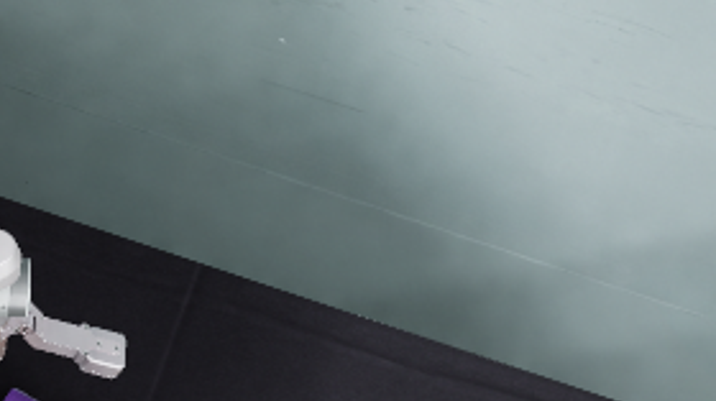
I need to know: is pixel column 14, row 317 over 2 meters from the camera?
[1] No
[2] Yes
[2]

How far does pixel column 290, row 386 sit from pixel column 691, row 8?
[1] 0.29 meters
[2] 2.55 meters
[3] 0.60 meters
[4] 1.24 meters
[3]

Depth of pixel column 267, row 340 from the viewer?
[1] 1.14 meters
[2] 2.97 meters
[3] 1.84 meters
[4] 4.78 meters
[4]

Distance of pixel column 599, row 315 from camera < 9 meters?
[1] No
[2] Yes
[2]

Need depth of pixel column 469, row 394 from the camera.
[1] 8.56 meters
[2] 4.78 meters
[2]

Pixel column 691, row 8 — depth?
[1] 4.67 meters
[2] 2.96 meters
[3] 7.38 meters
[1]

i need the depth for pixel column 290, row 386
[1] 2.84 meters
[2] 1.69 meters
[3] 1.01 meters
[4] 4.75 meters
[4]

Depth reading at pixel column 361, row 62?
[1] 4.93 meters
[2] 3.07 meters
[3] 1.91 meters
[1]

